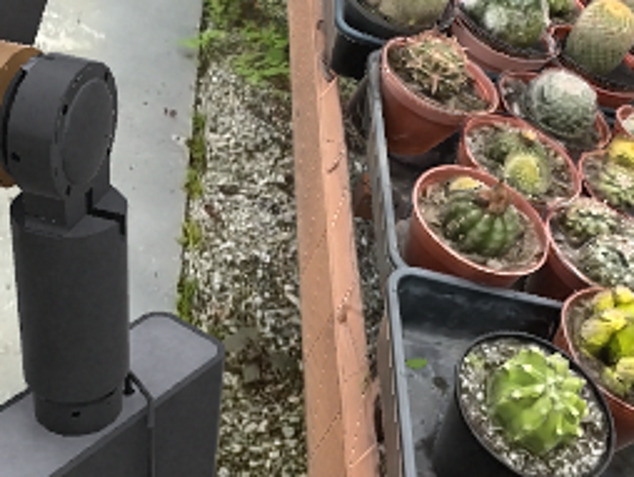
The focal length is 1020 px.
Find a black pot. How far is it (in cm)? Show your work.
Location: (525, 440)
Edges: (444, 414), (608, 409)
Size in the image = √((608 - 444)² + (414 - 409)²) = 164 px
Physical size ≈ 9.7 cm
Distance from the camera = focal length · physical size / size in the image = 1020 · 9.7 / 164 = 60.3 cm
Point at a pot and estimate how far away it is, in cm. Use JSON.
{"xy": [500, 223], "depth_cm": 66.3}
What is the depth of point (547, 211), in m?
0.720
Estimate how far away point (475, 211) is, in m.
0.663
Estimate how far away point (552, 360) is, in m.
0.571
